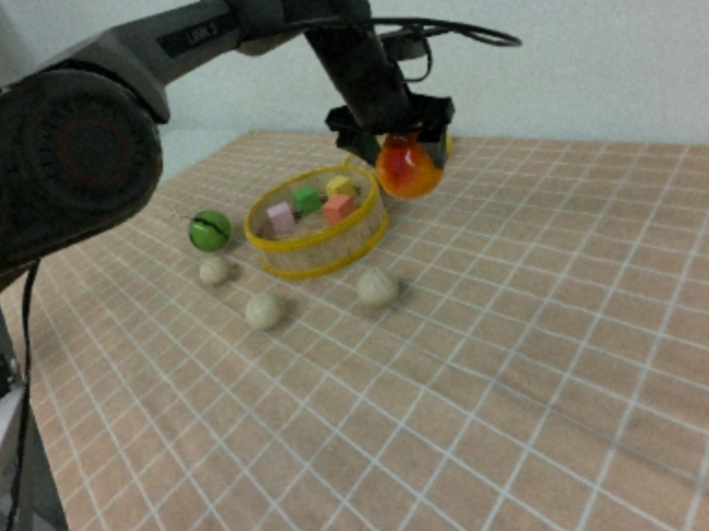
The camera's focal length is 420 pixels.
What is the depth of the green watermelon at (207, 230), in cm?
71.6
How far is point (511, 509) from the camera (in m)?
0.30
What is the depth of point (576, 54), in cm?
62.1
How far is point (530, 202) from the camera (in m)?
0.59
